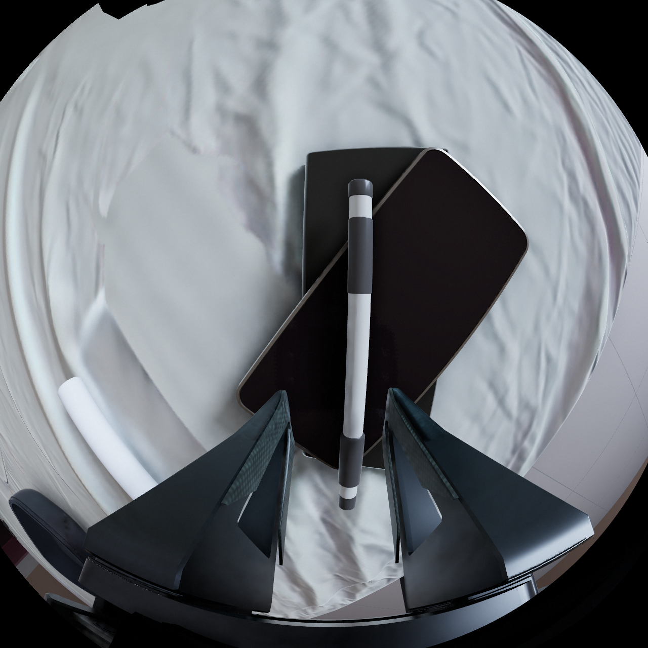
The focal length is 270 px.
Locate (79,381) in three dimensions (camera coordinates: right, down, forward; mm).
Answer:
(-182, 43, 140)

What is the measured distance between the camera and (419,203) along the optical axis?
0.348ft

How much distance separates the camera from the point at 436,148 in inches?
3.97

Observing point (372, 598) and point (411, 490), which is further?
point (372, 598)

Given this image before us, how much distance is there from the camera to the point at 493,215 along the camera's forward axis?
0.345 feet

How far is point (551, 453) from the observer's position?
0.722m

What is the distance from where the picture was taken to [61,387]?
127 mm

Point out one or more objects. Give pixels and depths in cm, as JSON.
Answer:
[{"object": "white paper roll", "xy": [118, 452], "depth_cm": 14.0}, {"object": "white pen", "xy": [360, 245], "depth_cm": 10.0}]

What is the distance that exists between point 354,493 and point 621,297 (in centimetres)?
130.5

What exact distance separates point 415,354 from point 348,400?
37 mm

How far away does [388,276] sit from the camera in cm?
11.2

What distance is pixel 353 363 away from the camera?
109 millimetres

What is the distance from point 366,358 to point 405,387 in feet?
0.089

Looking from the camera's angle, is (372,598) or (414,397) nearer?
(414,397)

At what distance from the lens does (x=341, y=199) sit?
11.6 centimetres

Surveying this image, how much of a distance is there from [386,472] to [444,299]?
7.7cm

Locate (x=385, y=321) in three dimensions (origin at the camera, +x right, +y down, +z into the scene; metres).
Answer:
(0.027, -0.001, 0.115)
